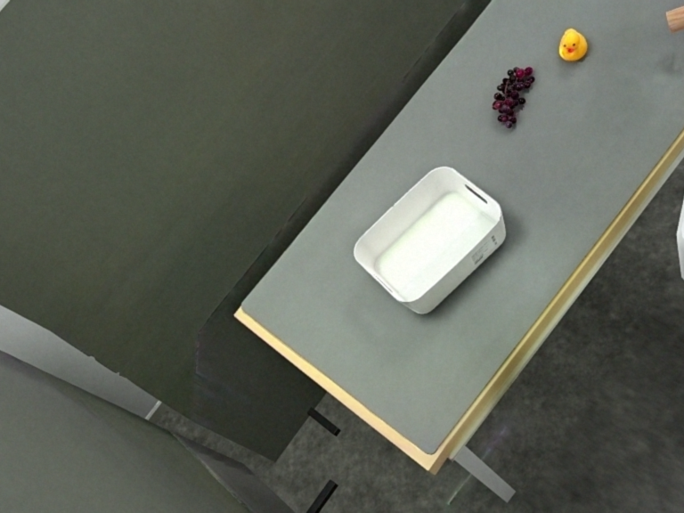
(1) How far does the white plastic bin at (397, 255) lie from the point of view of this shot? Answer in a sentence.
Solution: The white plastic bin at (397, 255) is at a depth of 1.68 metres.
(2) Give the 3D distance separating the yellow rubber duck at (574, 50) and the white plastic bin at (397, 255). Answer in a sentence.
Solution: distance from the yellow rubber duck at (574, 50) to the white plastic bin at (397, 255) is roughly 0.62 metres
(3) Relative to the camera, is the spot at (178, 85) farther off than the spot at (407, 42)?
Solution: No
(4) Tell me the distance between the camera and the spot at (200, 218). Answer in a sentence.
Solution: The spot at (200, 218) appears at a camera distance of 1.79 metres.
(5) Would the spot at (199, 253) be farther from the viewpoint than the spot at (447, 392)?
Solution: Yes
